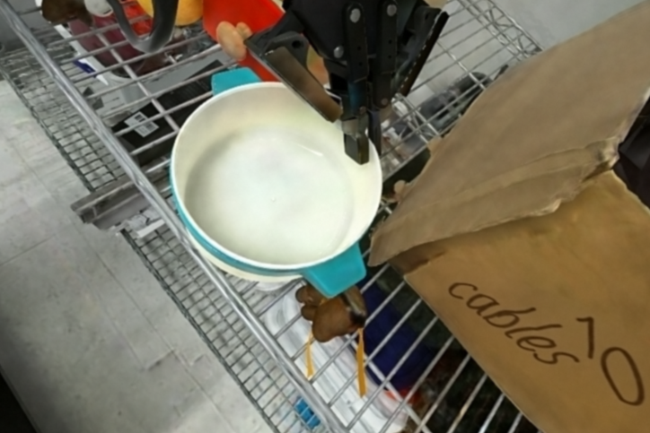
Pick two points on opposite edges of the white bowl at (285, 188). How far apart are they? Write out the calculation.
True size ≈ 12.5 cm
Edges: (179, 132), (358, 240)
Size in the image = √((358 − 179)² + (240 − 132)²) = 209 px
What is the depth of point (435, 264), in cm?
28.8
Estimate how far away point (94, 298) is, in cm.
85.2
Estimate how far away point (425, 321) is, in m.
0.693
